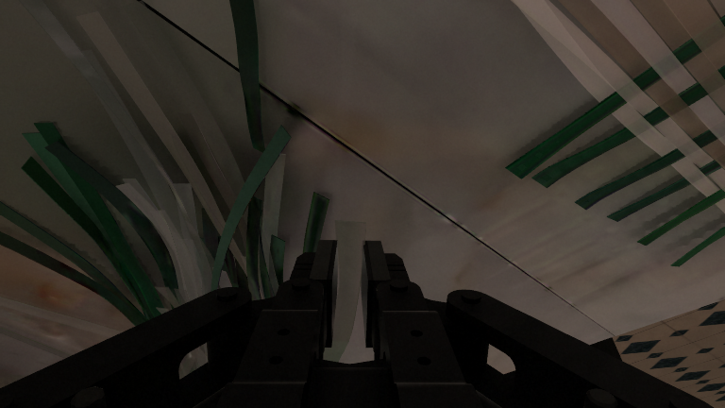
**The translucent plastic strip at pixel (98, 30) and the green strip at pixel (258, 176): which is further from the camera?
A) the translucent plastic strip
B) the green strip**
B) the green strip

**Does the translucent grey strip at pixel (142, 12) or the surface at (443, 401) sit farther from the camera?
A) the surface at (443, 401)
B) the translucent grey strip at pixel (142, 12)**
B) the translucent grey strip at pixel (142, 12)

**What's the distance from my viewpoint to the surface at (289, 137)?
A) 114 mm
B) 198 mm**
B) 198 mm

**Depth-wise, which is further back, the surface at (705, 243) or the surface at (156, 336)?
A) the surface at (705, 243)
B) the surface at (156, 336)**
A) the surface at (705, 243)

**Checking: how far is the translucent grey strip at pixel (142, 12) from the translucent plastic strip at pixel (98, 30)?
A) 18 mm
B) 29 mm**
A) 18 mm

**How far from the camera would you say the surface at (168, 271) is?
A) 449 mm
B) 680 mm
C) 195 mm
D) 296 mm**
D) 296 mm

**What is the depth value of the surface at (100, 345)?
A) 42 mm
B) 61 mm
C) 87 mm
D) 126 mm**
C) 87 mm

